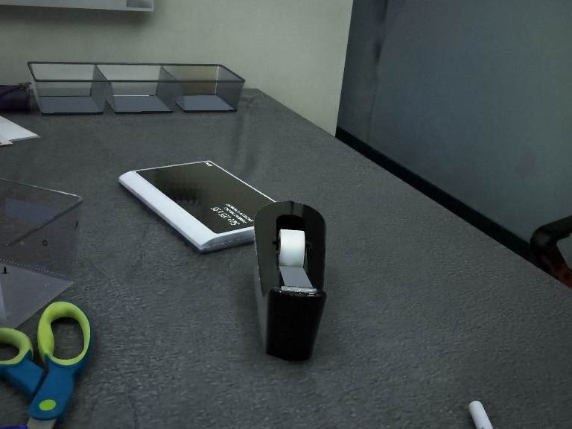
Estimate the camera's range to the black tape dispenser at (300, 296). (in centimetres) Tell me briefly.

It's roughly 45.0 cm from the lens.

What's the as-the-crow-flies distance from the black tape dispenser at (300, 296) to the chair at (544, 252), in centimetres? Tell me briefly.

Close to 76.7 cm.

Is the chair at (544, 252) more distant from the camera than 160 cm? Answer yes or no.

No.

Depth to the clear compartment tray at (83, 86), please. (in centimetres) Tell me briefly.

That's 97.5 cm.

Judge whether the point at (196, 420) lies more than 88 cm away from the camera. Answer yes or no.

No.

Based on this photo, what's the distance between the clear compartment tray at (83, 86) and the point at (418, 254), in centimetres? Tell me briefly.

Just about 58.0 cm.

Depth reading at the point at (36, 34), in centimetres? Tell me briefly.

108.4 cm, roughly.

